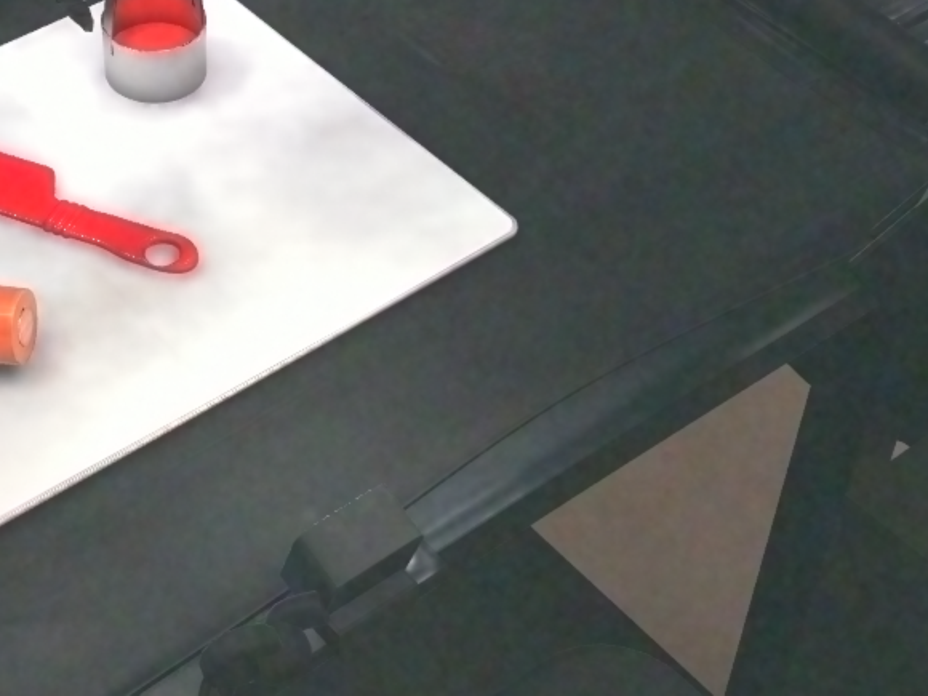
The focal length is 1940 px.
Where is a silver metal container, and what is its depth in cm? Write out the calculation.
Pixel: (162, 76)
Opposite edges: (100, 24), (206, 24)
Size in pixels = 206 - 100 = 106 px
Physical size ≈ 5.7 cm
Depth = focal length × physical size / size in pixels = 1940 × 5.7 / 106 = 104.3 cm
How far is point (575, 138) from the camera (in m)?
0.991
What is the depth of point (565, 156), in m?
0.981
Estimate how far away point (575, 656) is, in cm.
96.0
